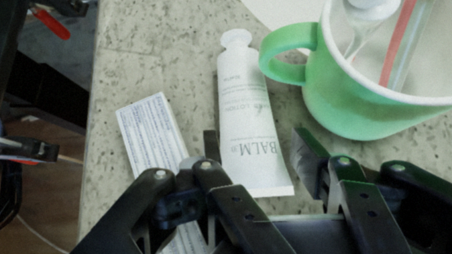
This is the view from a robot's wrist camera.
<question>What's the left-right and up-down distance between where the gripper is pointing and the surface at [141, 59], in cm?</question>
<answer>7.5 left, 3.4 up</answer>
<question>Sideways, where's the surface at [337, 144] compared to the fingertips, in cm?</question>
<answer>6.1 right</answer>
<question>Sighting down the gripper, is the surface at [404, 133] within 5 cm of that line? Reply YES or NO.</question>
<answer>NO</answer>
<question>How far should I advance the hand so its fingertips are level with the surface at [141, 59], in cm? Number only.</question>
<answer>8.7</answer>
<question>Homework: given the wrist camera view, must the robot's hand move up or down to point directly at the surface at [337, 144]?</question>
<answer>down</answer>
<question>From the tips of the fingers, how far forward along the approach axis is the surface at [337, 144], in cm? Number only.</question>
<answer>2.3</answer>
